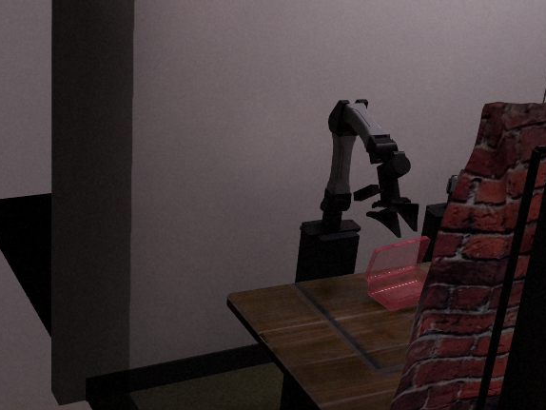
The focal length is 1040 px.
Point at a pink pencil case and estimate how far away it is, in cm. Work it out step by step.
Pixel: (390, 284)
Opposite edges: (393, 243), (409, 306)
Size in the image = √((409 - 393)² + (306 - 243)²) = 65 px
True size ≈ 18.6 cm
Depth = focal length × true size / size in the image = 1040 × 18.6 / 65 = 297.6 cm
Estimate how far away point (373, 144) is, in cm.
302.9
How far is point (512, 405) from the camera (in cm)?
182.5
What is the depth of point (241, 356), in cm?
415.3
